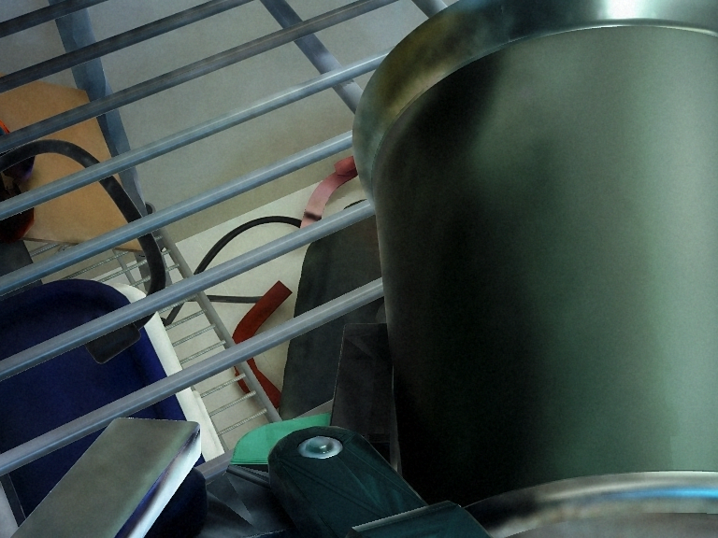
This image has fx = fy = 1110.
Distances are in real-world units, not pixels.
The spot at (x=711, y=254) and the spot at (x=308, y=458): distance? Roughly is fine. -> 5 centimeters
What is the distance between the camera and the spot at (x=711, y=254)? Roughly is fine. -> 13 centimeters
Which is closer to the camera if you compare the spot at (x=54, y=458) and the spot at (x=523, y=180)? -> The spot at (x=523, y=180)
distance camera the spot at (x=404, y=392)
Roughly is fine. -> 14 centimeters
